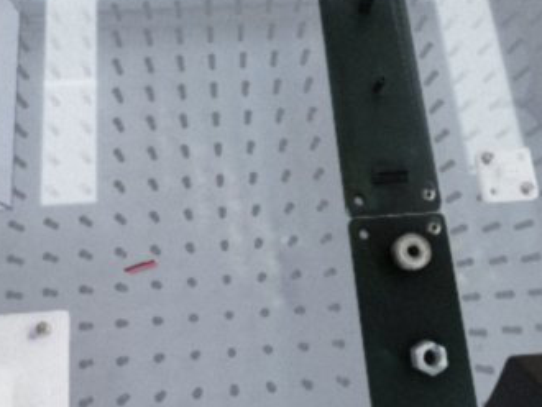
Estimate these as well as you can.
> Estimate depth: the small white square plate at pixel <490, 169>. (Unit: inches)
13.6 inches
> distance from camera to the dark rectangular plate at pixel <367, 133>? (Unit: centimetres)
34.4 centimetres
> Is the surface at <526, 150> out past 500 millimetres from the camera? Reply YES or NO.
NO
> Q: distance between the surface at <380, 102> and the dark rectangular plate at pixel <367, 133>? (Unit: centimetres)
2.8 centimetres
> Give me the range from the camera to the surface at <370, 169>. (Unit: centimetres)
33.7 centimetres
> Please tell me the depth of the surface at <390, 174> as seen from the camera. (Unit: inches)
13.3 inches
